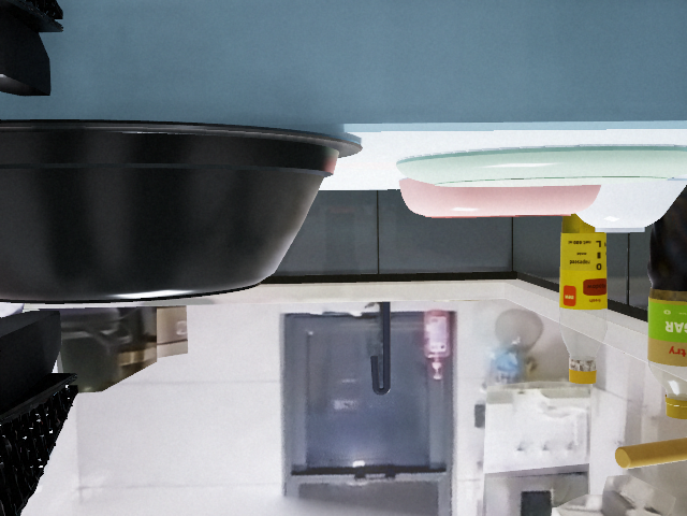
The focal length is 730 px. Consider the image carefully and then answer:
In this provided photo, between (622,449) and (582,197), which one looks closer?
(582,197)

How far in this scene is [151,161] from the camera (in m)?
0.177

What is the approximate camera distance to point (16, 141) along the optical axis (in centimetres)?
17.0

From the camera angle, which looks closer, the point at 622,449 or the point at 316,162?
the point at 316,162

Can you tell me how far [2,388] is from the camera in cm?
15.2

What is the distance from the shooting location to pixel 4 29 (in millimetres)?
156

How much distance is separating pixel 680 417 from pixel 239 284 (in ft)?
2.218

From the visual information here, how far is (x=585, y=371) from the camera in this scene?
2.423 ft

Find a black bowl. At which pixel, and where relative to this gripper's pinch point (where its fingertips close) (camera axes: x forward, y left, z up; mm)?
[111,184], offset (-14, -20, 4)

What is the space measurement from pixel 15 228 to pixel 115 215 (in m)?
0.025

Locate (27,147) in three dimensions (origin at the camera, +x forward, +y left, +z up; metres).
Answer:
(0.170, 0.074, 0.026)

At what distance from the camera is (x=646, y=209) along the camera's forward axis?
605 mm

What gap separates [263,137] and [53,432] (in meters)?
0.088

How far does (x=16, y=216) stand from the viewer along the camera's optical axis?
18.2 cm

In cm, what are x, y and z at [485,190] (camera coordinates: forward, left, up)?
(45.9, -9.0, 4.2)

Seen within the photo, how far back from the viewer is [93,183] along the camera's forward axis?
0.178 meters

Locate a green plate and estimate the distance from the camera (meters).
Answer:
(579,158), 0.269 meters

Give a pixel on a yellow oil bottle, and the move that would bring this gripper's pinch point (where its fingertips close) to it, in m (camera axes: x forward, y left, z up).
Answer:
(578,337), offset (0.538, -0.312, -0.093)

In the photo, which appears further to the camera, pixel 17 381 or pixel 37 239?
pixel 37 239

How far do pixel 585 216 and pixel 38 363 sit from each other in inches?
21.49
